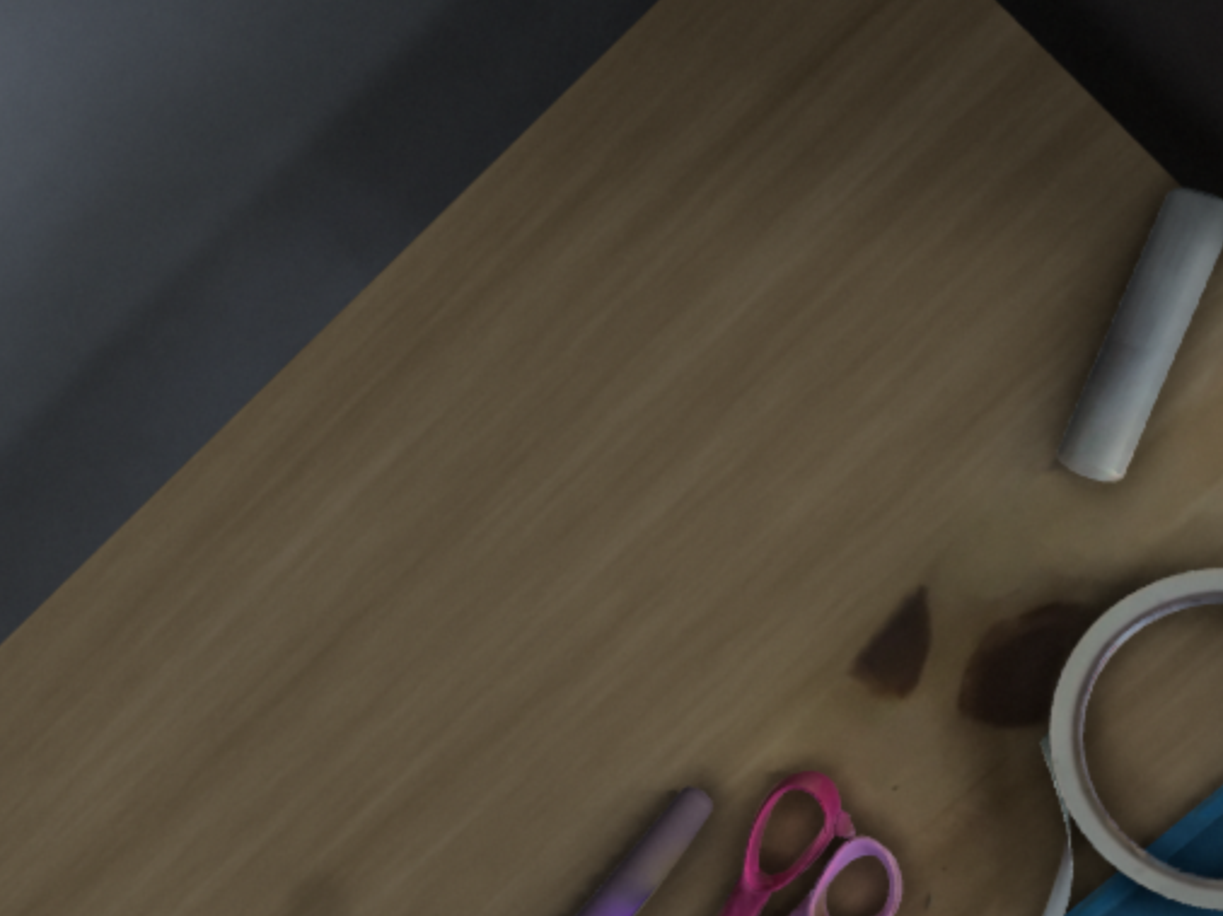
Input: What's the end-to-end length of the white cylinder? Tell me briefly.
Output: Maybe 9.2 centimeters.
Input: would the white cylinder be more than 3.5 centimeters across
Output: No
